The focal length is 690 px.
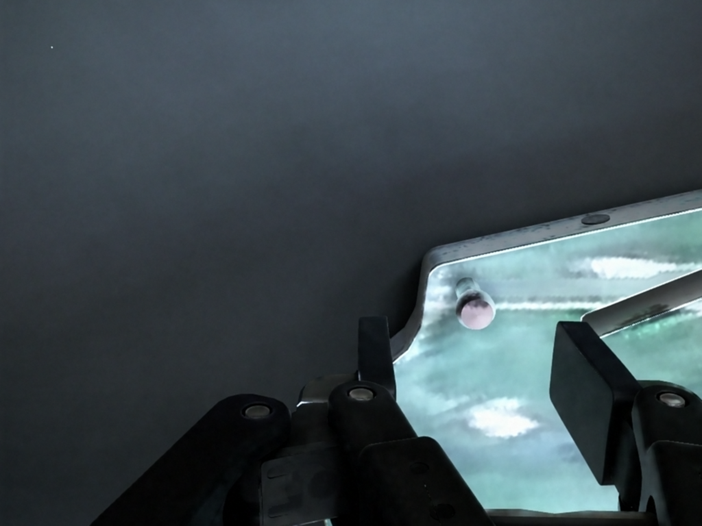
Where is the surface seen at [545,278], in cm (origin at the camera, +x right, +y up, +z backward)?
(6.4, -0.5, -22.9)

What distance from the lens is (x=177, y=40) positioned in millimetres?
230

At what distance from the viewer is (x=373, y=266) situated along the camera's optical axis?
0.826 ft

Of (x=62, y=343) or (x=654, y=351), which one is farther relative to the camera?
(x=62, y=343)

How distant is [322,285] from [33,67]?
0.12 meters

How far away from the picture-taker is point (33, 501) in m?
0.29

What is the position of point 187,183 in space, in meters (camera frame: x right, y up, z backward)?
(-0.058, 0.028, -0.245)

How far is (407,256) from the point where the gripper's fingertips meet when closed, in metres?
0.08

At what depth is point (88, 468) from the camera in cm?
28.2

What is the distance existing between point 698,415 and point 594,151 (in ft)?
0.45

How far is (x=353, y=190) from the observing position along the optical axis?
0.24m

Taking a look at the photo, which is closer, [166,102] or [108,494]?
[166,102]

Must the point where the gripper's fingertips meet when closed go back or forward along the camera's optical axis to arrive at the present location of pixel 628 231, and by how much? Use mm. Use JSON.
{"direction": "forward", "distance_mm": 50}

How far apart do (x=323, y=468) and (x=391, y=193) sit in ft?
0.45

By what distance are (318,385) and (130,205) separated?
0.450ft

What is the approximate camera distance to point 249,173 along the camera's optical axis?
0.797 ft

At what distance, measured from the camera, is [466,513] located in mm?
88

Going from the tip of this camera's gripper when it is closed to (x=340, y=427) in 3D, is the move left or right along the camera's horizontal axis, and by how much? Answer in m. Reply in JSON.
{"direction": "left", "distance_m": 0.031}

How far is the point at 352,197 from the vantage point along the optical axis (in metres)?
0.24

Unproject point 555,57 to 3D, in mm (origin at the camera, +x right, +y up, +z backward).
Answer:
(67, 67, -228)

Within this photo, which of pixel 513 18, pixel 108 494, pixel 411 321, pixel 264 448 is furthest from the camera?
pixel 108 494

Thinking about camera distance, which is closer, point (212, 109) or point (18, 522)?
point (212, 109)

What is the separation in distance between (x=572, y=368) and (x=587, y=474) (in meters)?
0.11

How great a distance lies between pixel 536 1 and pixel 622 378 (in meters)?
0.14

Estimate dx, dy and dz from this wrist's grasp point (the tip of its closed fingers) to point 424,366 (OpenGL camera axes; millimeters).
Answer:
(-4, -13, -67)

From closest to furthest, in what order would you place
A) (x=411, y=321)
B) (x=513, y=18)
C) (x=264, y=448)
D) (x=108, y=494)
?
(x=264, y=448) < (x=513, y=18) < (x=411, y=321) < (x=108, y=494)

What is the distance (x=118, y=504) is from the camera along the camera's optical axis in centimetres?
9.5
